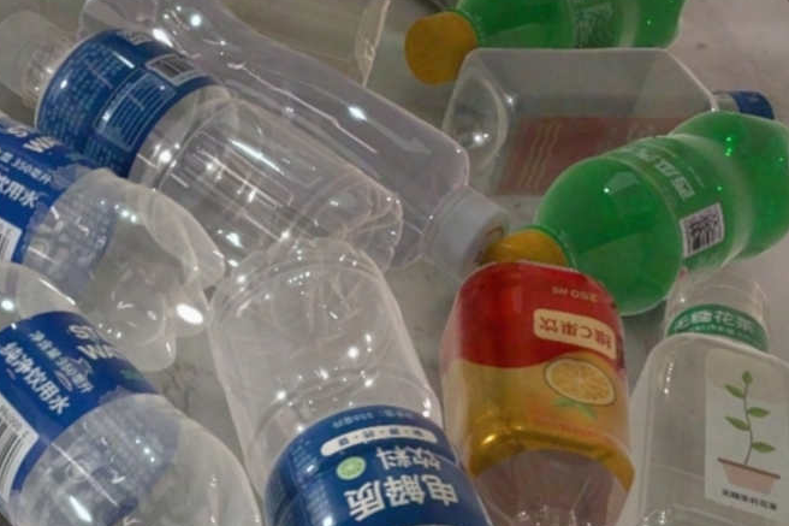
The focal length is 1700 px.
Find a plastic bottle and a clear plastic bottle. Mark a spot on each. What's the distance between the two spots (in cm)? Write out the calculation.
Plastic bottle: pixel (567, 433), depth ≈ 52.3 cm
Clear plastic bottle: pixel (135, 482), depth ≈ 45.0 cm
Gap in the image plane ≈ 12.4 cm
Depth gap = 52.3 - 45.0 = 7.3 cm
Straight-line distance = √(gap in the image plane² + depth gap²) = √(12.4² + 7.3²) = 14.4 cm
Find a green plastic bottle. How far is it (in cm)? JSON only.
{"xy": [755, 201], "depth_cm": 67.0}
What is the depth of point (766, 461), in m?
0.519
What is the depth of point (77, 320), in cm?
50.2
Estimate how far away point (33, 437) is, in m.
0.467
